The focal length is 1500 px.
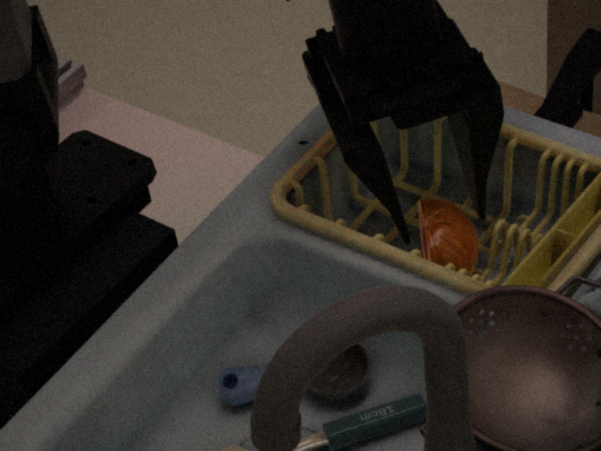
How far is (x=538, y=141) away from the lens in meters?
0.89

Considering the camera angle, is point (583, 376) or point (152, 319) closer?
point (583, 376)

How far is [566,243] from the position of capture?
2.757 feet

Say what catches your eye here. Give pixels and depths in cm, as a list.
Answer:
- beige spatula (383, 421): 82.2 cm
- yellow dish drainer (555, 249): 84.9 cm

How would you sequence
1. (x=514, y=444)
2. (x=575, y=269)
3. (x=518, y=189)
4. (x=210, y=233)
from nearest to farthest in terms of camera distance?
(x=514, y=444) < (x=575, y=269) < (x=210, y=233) < (x=518, y=189)

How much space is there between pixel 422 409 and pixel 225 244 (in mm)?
148

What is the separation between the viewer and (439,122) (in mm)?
919

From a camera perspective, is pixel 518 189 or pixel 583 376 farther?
pixel 518 189

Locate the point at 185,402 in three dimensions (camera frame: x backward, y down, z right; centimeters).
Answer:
(-86.1, 10.1, -6.6)

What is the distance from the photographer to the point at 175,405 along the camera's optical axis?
2.812 feet

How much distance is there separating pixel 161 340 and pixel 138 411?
0.04m

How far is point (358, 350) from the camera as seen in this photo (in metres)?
0.85

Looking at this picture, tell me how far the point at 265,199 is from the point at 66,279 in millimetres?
134

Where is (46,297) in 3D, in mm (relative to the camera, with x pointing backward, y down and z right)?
(-906, 44, -153)

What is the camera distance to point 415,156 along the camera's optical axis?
973mm

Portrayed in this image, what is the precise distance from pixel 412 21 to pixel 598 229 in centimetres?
15.6

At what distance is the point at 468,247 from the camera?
85.7 centimetres

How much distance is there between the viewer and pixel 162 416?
0.85 meters
